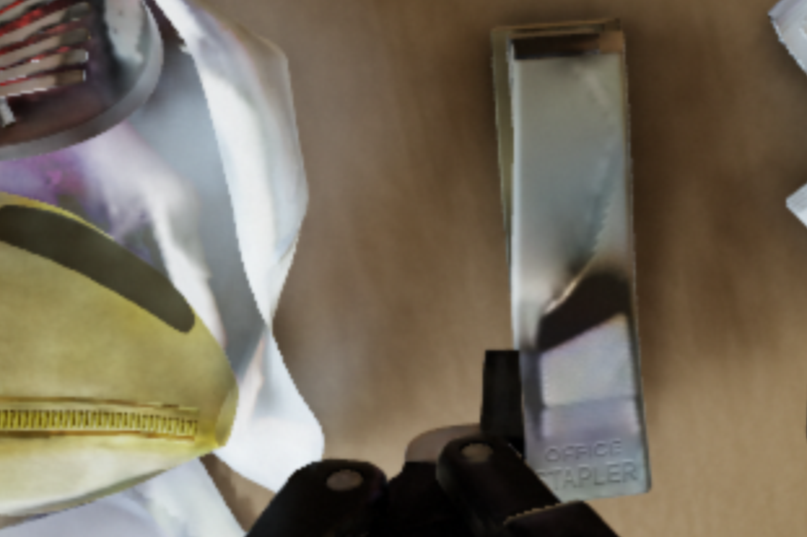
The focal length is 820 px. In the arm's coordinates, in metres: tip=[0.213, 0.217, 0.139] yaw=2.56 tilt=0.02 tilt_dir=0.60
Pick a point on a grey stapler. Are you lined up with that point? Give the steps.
Grey stapler: pixel (592, 434)
Where the gripper would land: (627, 299)
Error right in the picture ≈ -0.009 m
Error up in the picture ≈ -0.036 m
Picture right, in the arm's axes = (cos(yaw), sin(yaw)) = (cos(2.56), sin(2.56)) = (-0.836, 0.549)
Picture up, in the arm's axes = (-sin(yaw), cos(yaw)) = (-0.549, -0.836)
Move = error right * picture right + error up * picture up = -0.009 * (-0.836, 0.549) + (-0.036) * (-0.549, -0.836) = (0.027, 0.025) m
New position = tip + move = (0.213, 0.217) + (0.027, 0.025) = (0.240, 0.242) m
Length of the move = sqrt(0.027^2 + 0.025^2) = 0.037 m
Lined up (within 0.02 m)? 0.037 >= 0.02, so no
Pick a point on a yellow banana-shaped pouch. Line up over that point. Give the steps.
Yellow banana-shaped pouch: pixel (53, 354)
Where the gripper would land: (627, 299)
Error right in the picture ≈ -0.148 m
Error up in the picture ≈ -0.010 m
Picture right, in the arm's axes = (cos(yaw), sin(yaw)) = (cos(2.56), sin(2.56)) = (-0.836, 0.549)
Picture up, in the arm's axes = (-sin(yaw), cos(yaw)) = (-0.549, -0.836)
Move = error right * picture right + error up * picture up = -0.148 * (-0.836, 0.549) + (-0.010) * (-0.549, -0.836) = (0.129, -0.073) m
New position = tip + move = (0.213, 0.217) + (0.129, -0.073) = (0.342, 0.144) m
Length of the move = sqrt(0.129^2 + (-0.073)^2) = 0.148 m
Lined up before moving (within 0.02 m)? 0.148 >= 0.02, so no
